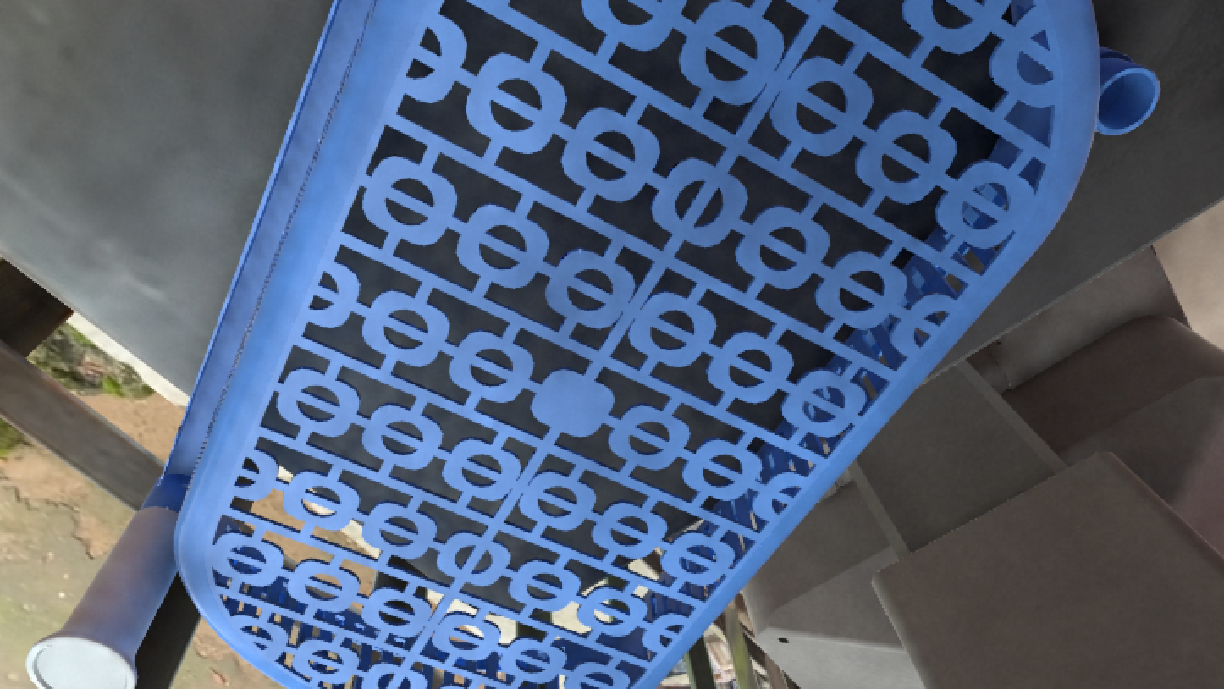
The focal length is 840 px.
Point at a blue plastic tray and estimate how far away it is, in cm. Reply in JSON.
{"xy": [249, 344], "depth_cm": 22.8}
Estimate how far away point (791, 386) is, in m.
0.232
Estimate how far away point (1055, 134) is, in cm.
19.7
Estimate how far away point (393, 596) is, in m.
0.270
